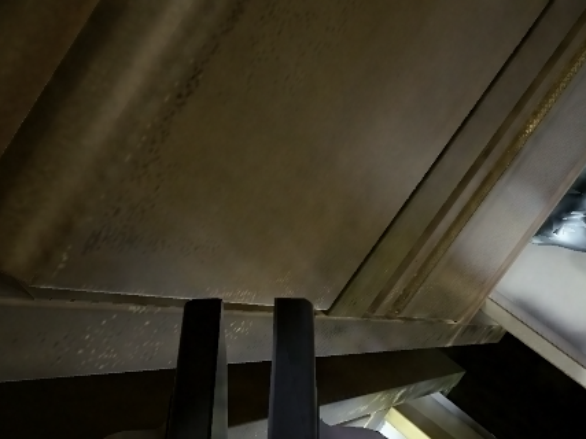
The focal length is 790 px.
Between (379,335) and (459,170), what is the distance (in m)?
0.102

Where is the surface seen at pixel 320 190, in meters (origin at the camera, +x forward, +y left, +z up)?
(0.215, -0.007, 0.008)

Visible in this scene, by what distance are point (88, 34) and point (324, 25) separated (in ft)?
0.185

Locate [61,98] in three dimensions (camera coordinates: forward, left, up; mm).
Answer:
(129, 38, 20)

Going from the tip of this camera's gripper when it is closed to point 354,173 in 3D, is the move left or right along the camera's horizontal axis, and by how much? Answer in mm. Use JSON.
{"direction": "right", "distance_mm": 25}

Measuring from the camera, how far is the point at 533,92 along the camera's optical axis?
32.1 cm

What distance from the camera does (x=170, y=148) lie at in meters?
0.149

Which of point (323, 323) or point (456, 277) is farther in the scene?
point (456, 277)

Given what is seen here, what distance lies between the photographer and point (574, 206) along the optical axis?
65.6 cm

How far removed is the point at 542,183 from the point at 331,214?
0.257 m

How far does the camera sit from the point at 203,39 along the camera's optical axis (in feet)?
0.448

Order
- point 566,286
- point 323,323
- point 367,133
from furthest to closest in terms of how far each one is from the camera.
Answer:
point 566,286
point 323,323
point 367,133

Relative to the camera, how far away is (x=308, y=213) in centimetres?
21.8

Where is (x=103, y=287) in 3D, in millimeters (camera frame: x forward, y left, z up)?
(159, 38, -14)

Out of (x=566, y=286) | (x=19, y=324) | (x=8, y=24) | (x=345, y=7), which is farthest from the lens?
(x=566, y=286)

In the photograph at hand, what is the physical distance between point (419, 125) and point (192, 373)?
0.142 meters

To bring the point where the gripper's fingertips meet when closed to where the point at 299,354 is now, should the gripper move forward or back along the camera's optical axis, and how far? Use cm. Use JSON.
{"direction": "back", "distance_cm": 1.9}

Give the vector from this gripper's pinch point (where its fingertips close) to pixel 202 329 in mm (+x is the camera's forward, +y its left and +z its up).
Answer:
(-15, 7, 4)

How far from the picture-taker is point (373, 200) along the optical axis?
25.3 centimetres

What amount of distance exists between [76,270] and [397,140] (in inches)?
4.68

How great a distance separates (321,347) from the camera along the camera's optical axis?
0.313 metres

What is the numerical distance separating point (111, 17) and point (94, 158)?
0.081 feet

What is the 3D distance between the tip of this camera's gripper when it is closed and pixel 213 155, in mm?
39

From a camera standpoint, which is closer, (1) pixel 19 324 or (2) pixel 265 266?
(1) pixel 19 324

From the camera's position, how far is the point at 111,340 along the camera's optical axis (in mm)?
178

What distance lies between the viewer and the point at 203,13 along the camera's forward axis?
0.134 m

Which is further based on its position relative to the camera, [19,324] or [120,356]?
[120,356]
